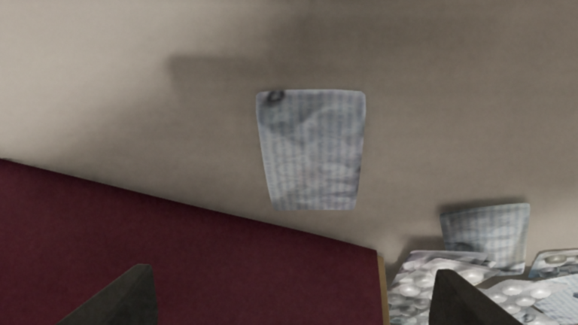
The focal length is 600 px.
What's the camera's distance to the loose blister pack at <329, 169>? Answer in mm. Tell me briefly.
Close to 206 mm.
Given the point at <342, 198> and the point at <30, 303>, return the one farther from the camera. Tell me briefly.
The point at <342, 198>, I'd say.
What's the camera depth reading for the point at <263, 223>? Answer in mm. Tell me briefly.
Looks like 254 mm.
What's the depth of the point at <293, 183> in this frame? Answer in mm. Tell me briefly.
Depth: 217 mm.
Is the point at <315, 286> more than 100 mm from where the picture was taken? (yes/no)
yes
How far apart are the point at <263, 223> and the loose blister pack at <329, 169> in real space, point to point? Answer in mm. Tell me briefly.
My estimate is 58 mm.
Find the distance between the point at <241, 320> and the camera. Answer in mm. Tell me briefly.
Approximately 223 mm.
